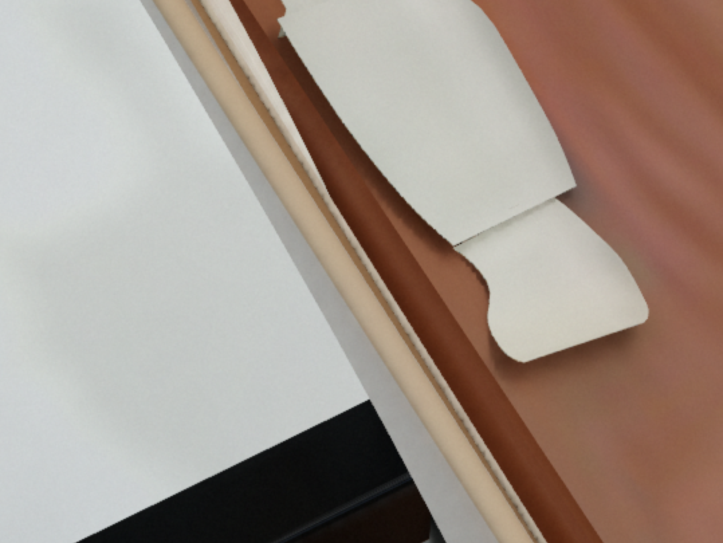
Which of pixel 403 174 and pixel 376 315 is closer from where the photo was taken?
pixel 376 315

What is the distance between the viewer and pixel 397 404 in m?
0.556

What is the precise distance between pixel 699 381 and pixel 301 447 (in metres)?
0.175

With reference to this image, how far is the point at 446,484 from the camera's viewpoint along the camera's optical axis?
0.554 metres

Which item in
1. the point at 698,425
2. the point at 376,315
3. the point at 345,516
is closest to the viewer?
the point at 376,315

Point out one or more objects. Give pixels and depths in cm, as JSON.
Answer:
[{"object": "white tape", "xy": [480, 138], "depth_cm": 73.1}]

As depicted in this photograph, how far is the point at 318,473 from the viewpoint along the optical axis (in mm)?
873

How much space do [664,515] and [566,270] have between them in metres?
0.045

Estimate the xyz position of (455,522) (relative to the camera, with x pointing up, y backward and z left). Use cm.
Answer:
(-3.2, -57.7, -1.2)

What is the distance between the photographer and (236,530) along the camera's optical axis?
2.842 ft

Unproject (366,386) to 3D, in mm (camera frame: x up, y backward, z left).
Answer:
(-15, -606, -1)

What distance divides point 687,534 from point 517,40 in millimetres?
94

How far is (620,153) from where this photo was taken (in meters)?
0.735

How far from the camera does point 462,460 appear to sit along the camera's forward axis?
531mm

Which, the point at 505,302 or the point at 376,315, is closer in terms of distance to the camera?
the point at 376,315

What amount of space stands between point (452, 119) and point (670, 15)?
0.043 m

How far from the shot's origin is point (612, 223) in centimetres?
72.8

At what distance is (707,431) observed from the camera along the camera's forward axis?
0.709m
